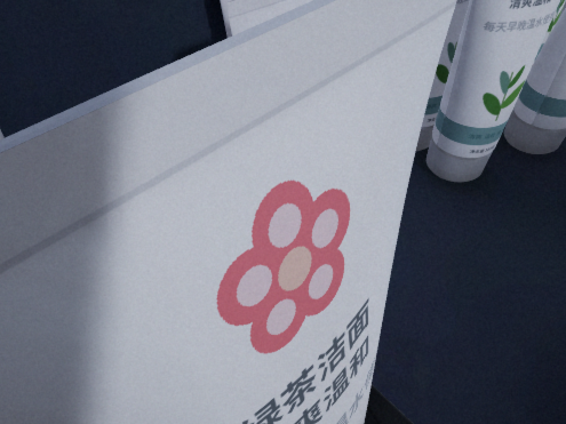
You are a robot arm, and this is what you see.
<question>How far does the arm still need to advance before the fingertips are even with the white tube at <468, 144>?
A. 0.091 metres
B. 0.173 metres</question>
<answer>B. 0.173 metres</answer>
<question>For a straight-on approach to the white tube at <468, 144>, what lateral and vertical repositioning does the gripper need first?
A. left 0.120 metres and down 0.023 metres
B. right 0.120 metres and up 0.023 metres
C. right 0.120 metres and down 0.023 metres
D. left 0.120 metres and up 0.023 metres</question>
<answer>B. right 0.120 metres and up 0.023 metres</answer>
